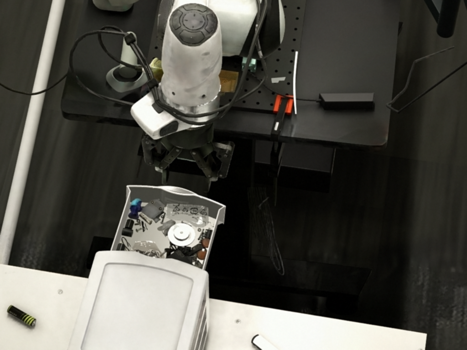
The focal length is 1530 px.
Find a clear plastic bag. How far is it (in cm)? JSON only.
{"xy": [176, 213], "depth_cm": 247.1}
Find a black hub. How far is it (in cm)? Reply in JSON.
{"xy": [353, 100], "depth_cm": 276.7}
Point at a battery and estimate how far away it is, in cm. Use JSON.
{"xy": [22, 315], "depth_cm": 248.5}
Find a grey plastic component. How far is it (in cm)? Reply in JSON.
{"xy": [153, 212], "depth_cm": 247.0}
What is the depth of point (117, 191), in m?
3.618
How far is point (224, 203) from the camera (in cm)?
311.0
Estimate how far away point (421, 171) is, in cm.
365.5
